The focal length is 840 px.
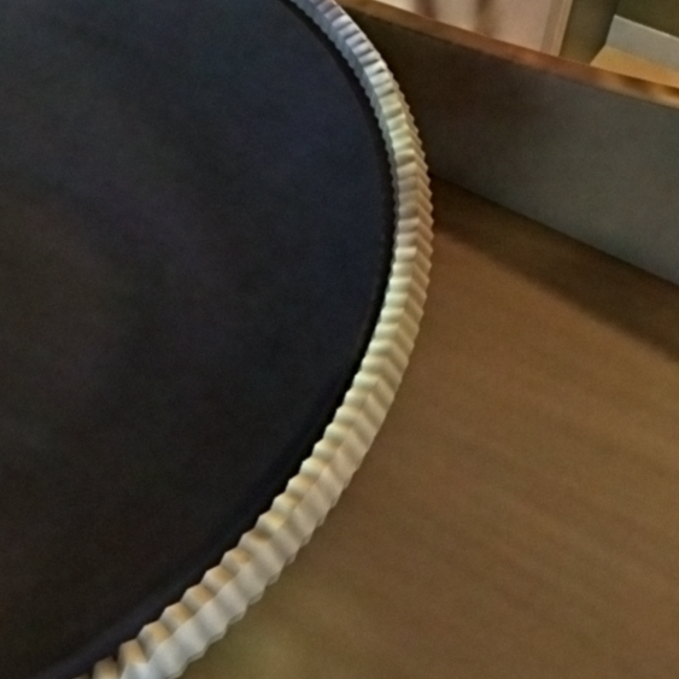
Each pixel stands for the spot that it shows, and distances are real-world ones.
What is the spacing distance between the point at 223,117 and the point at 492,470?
11.5 centimetres

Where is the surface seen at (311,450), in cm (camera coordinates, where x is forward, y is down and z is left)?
(13.9, 1.8, 0.5)

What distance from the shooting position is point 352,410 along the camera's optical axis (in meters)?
0.138

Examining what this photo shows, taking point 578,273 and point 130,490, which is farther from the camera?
point 578,273

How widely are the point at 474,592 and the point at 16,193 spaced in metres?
0.162

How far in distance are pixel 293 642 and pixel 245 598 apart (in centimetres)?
5.9

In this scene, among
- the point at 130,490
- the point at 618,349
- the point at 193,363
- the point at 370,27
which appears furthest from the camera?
the point at 370,27

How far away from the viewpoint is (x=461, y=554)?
0.187 m

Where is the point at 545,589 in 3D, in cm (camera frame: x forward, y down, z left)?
(18.2, 5.5, -4.6)

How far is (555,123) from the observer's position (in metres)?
0.235

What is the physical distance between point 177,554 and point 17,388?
8.1 cm

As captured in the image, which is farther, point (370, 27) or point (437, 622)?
point (370, 27)

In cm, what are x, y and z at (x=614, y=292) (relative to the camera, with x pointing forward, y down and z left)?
(23.4, -1.3, -7.7)

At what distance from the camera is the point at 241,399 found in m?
0.175

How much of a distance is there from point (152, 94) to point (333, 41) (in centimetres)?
5.9

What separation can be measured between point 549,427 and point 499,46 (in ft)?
0.360

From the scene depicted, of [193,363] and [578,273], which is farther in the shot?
[578,273]

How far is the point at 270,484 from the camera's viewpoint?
136 mm

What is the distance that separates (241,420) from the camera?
170 mm

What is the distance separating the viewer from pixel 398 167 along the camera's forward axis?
6.87 inches

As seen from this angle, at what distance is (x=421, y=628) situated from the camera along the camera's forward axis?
0.177 m

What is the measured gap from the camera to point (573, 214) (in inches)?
9.59

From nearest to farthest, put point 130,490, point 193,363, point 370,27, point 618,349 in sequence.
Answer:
point 130,490
point 193,363
point 618,349
point 370,27
